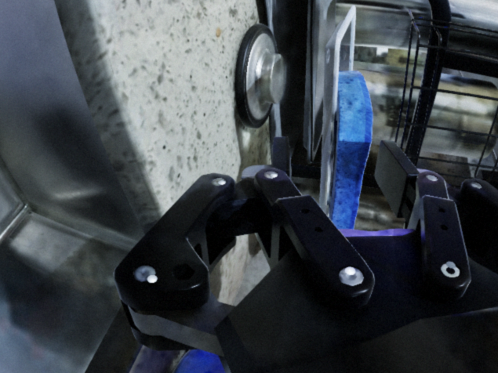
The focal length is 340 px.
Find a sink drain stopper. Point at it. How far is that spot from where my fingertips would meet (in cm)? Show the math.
Where the fingertips would meet: at (332, 155), depth: about 17.0 cm
Sink drain stopper: at (253, 74), depth: about 24.4 cm
Forward = object depth - fingertip depth = 24.4 - 17.0 = 7.4 cm
Right of the fingertips: about -4.3 cm
Down from the fingertips: about -5.8 cm
Straight-line distance = sqrt(forward^2 + right^2 + down^2) = sqrt(7.4^2 + (-4.3)^2 + (-5.8)^2) = 10.3 cm
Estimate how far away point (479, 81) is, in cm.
30.9
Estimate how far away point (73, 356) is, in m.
0.14
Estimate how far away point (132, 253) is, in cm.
8.1
